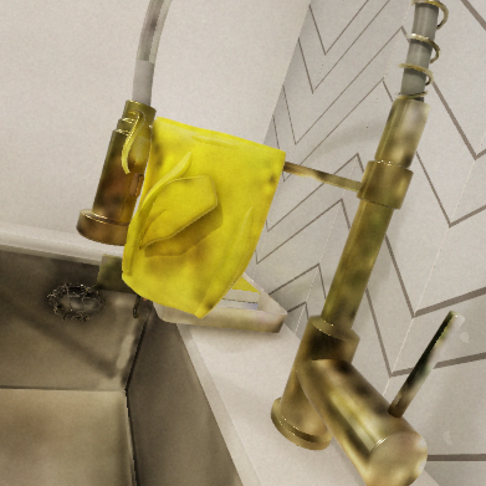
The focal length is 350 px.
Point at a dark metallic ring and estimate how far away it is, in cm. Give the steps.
Pixel: (75, 297)
Opposite edges: (77, 286), (77, 319)
Span in pixels = 319 - 286 = 33 px
Actual span ≈ 4.8 cm
Distance = focal length × actual span / span in pixels = 350 × 4.8 / 33 = 50.9 cm
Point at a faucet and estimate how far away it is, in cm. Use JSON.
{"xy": [321, 402], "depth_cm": 24.0}
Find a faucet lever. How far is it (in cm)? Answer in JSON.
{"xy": [397, 412], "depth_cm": 20.6}
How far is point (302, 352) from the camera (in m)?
0.275
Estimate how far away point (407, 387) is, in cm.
20.3
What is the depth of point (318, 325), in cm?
27.0
